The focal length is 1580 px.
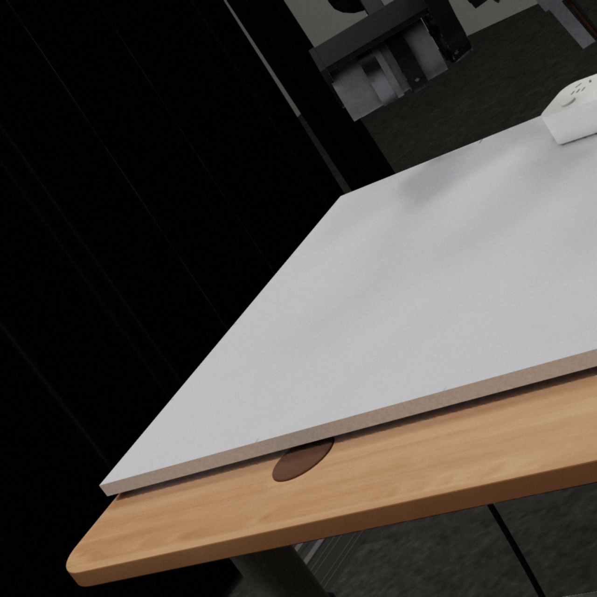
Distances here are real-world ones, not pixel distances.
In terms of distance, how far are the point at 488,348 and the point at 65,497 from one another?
1.376 meters

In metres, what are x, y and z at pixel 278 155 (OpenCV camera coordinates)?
(-0.036, -0.260, 2.863)

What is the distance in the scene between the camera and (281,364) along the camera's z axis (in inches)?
55.83

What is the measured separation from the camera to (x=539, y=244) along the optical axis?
130.5cm

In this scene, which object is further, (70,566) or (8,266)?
(8,266)

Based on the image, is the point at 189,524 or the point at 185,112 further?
the point at 185,112

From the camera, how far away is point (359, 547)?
252.9cm

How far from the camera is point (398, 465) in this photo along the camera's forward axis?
3.769 feet

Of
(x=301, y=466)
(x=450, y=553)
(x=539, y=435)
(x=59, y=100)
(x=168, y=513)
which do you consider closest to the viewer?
(x=539, y=435)

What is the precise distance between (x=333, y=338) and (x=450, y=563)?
1.004m

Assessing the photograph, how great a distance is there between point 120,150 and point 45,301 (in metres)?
0.327

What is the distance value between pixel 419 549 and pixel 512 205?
108.9 centimetres

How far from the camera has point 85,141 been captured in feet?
8.361

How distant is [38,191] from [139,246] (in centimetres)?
20.7

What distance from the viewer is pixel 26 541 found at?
94.32 inches

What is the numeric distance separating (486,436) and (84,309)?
1460 millimetres

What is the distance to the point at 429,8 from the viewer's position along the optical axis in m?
1.578

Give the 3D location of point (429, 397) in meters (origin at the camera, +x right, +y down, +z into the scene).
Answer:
(0.097, 0.073, 1.171)

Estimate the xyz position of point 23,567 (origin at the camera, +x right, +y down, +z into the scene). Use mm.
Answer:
(-410, 402, 2355)

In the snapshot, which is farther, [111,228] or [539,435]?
[111,228]

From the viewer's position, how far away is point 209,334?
8.852ft

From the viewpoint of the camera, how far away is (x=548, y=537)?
87.38 inches

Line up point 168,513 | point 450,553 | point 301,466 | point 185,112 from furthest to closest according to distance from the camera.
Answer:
point 185,112
point 450,553
point 168,513
point 301,466
